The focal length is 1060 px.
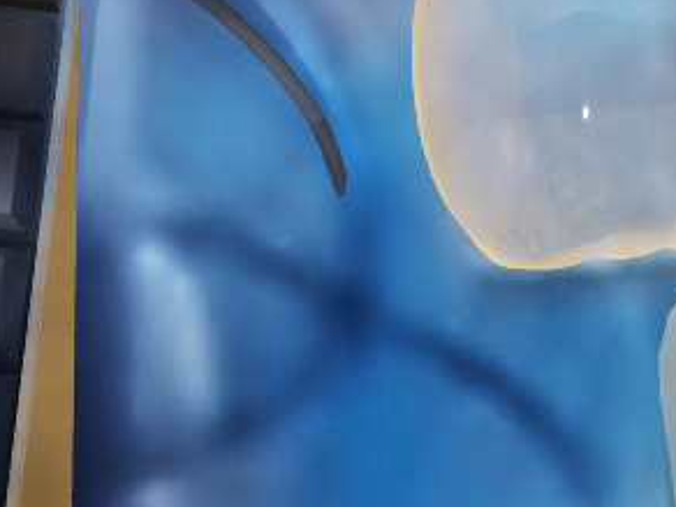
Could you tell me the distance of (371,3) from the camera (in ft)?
0.63

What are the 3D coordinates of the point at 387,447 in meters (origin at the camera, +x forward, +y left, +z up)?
(0.178, -0.008, -0.032)

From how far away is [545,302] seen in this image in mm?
188

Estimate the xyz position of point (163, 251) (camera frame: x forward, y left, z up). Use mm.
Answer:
(176, 28, 1)

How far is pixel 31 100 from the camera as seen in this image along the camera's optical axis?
0.526 feet

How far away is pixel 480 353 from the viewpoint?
18.4 cm

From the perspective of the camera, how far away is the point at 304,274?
0.18m

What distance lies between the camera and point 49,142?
165mm

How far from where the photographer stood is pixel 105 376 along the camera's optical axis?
17.1cm

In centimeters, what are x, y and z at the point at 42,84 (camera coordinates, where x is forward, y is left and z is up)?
(16.4, 4.5, 2.6)

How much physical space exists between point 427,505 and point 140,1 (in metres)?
0.10

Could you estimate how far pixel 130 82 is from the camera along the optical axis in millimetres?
180

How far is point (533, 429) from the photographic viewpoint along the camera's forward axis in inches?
7.23

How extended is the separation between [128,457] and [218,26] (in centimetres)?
7.4
